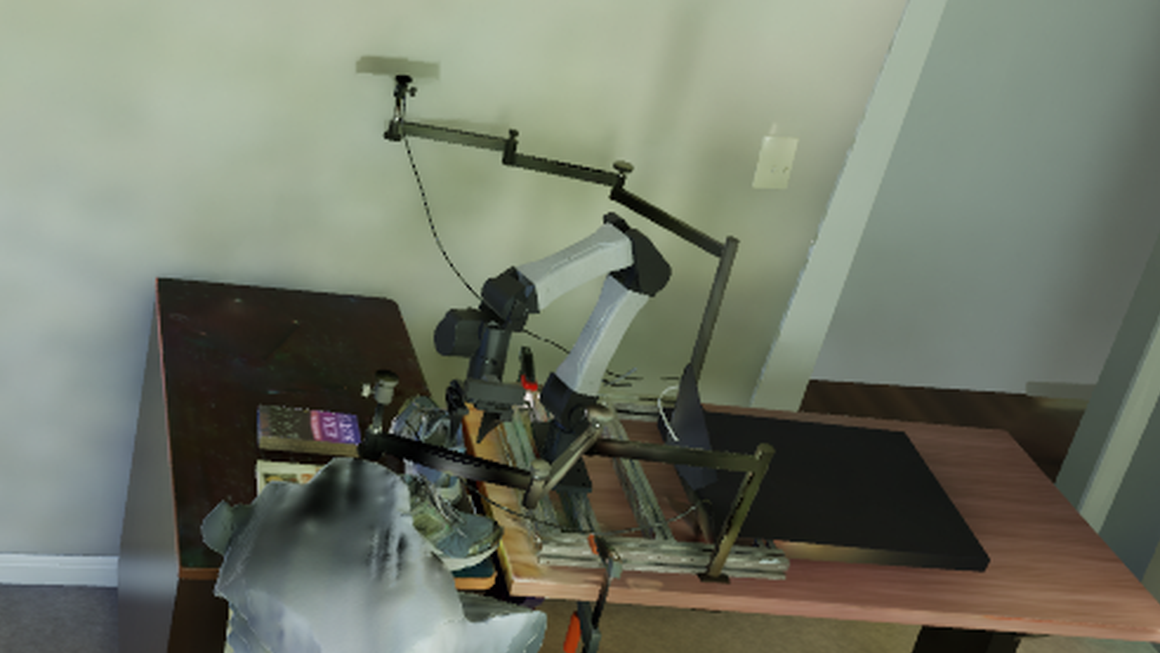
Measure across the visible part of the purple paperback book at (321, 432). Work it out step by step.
Actual size ≈ 17.3 cm
Edge pixels: (257, 426), (360, 436)
Size in pixels = √((360 − 257)² + (436 − 426)²) = 103 px
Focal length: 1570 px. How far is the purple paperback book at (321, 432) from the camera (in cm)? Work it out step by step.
Depth = focal length × actual size ÷ size in pixels = 1570 × 17.3 ÷ 103 = 263.7 cm
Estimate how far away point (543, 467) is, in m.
2.092
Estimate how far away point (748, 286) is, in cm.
336.6
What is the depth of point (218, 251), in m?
3.092
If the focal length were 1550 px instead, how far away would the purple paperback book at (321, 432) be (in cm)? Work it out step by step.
Depth = focal length × actual size ÷ size in pixels = 1550 × 17.3 ÷ 103 = 260.3 cm
